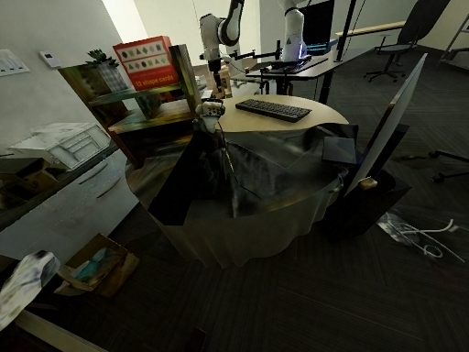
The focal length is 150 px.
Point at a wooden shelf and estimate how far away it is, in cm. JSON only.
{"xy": [140, 138], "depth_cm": 60.7}
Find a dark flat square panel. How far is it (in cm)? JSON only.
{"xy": [338, 148], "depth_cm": 50.9}
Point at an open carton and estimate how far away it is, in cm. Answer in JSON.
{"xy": [115, 262], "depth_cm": 93.8}
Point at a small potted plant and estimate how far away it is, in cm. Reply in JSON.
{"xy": [111, 78], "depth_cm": 47.2}
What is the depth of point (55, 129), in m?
1.101
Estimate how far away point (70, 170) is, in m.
1.027
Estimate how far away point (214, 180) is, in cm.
46.3
